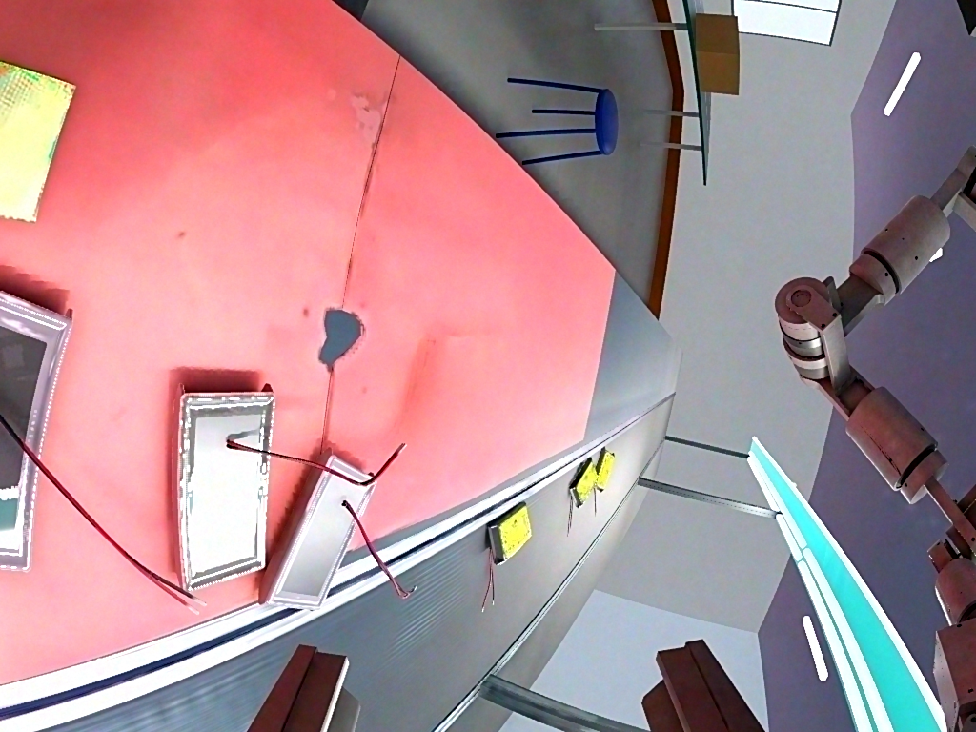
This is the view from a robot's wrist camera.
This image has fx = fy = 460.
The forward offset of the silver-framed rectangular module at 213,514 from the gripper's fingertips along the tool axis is 0.101 metres.
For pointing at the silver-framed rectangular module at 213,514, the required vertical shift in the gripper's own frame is down.
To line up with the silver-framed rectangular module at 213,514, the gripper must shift left.
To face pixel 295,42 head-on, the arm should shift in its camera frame up.
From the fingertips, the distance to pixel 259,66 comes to 0.275 metres.
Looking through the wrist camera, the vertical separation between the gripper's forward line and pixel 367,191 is 0.152 metres up.
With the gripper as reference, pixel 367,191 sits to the left.
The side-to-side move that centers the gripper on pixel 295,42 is 0.111 metres to the left.
